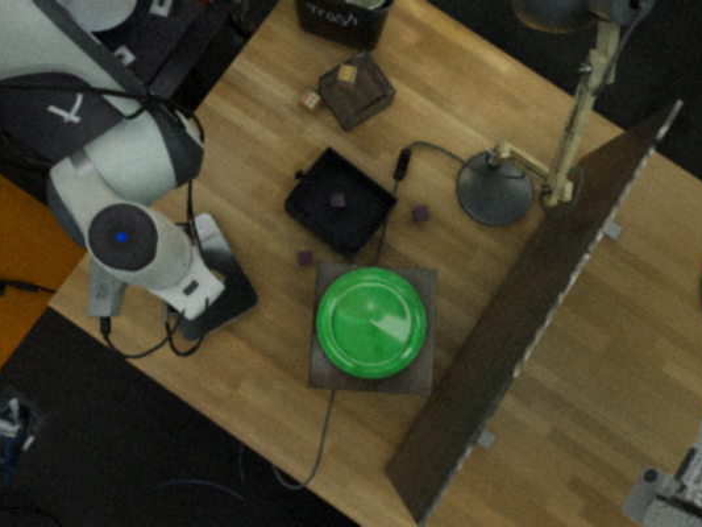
Is the small dark brown stool at 424,285 further away from the camera than the desk lamp at 477,194?
Answer:
No.
how much farther is the dark textured box at 361,107 compared to the green plate at 354,320
Use inches. Roughly is fine. Spell it out.
Answer:
Six inches.
What is the distance between the camera and the black open box at 302,204 (inches)? Roughly is fine. Spell it out.
Answer:
Forty-two inches.
is the dark wooden board at 415,485 closer than 60 inches to the camera
Answer:
Yes.
Work out how far the spot at 264,277 is from the camera's viewpoint. Use inches. Roughly is fine. Spell it out.
Answer:
Forty-two inches.
Of the two, the spot at 477,157 and the spot at 427,471, which is closest to the camera?
Answer:
The spot at 427,471.
